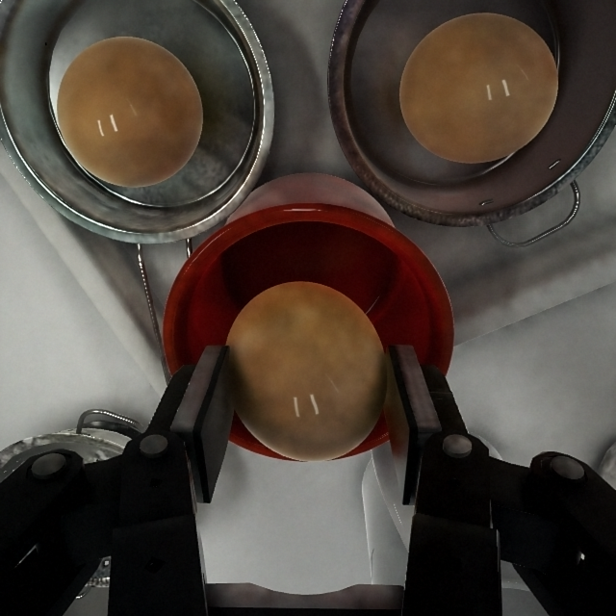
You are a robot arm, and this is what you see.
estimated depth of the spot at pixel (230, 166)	0.216 metres.
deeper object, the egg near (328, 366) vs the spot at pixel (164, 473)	The egg near (328, 366).
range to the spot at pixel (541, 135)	0.207 metres.
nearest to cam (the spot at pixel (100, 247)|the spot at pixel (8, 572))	The spot at pixel (8, 572).
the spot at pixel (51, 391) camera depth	0.272 metres.
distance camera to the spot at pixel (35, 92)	0.201 metres.
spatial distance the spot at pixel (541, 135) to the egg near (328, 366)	0.150 metres.
